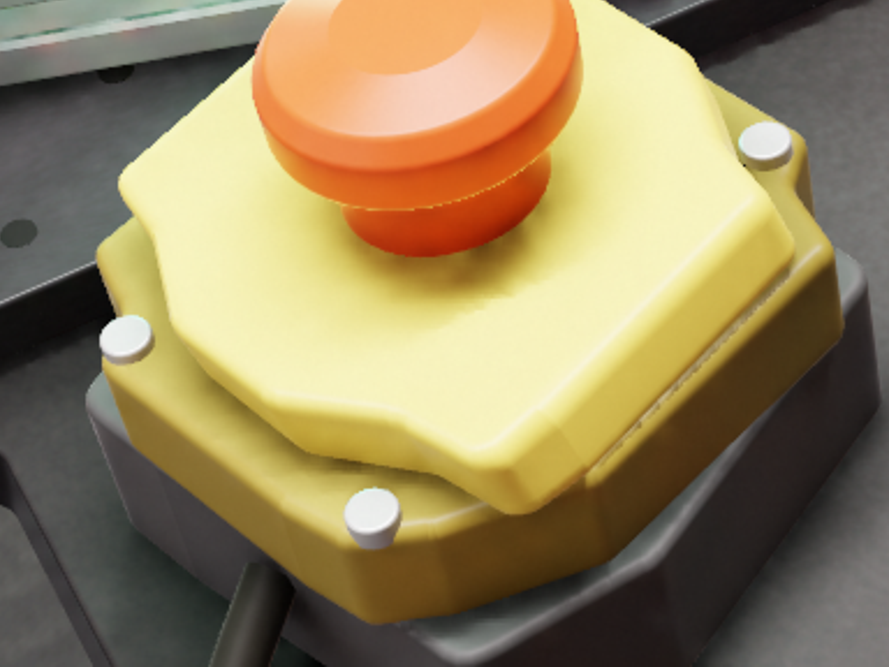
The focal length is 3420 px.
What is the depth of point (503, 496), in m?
0.426
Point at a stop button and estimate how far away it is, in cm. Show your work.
Pixel: (353, 385)
Edges: (177, 122), (772, 555)
Size in the image = sqrt((772 - 177)**2 + (555 - 122)**2) = 736 px
True size ~ 10.1 cm
Distance = focal length * true size / size in the image = 3420 * 10.1 / 736 = 46.9 cm
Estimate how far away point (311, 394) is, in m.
0.431
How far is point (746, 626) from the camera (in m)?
0.470
